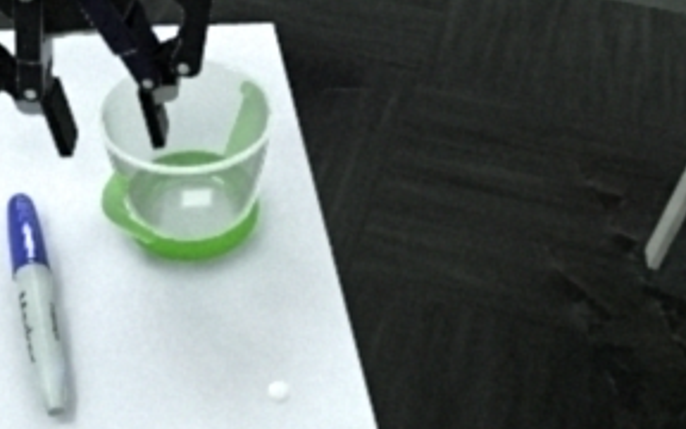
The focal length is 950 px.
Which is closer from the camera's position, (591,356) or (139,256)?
(139,256)

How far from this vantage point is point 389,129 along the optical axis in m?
1.590

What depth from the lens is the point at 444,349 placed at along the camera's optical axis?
4.196 feet

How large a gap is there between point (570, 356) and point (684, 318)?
0.188 meters

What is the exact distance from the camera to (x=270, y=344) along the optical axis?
459 mm

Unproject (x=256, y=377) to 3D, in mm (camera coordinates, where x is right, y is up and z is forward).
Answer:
(-40, -75, 445)

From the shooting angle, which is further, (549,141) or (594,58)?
(594,58)

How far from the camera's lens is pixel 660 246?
60.2 cm

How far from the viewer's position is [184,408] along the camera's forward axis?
0.431m

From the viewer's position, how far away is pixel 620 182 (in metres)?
1.536

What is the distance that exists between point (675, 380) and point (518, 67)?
683 mm

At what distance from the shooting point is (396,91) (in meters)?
1.665

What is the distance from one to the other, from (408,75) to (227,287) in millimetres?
1267

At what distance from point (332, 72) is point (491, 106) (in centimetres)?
28.9

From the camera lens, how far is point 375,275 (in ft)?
4.466

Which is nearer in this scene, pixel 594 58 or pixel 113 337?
pixel 113 337

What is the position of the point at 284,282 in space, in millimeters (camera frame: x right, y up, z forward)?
(-30, -34, 486)
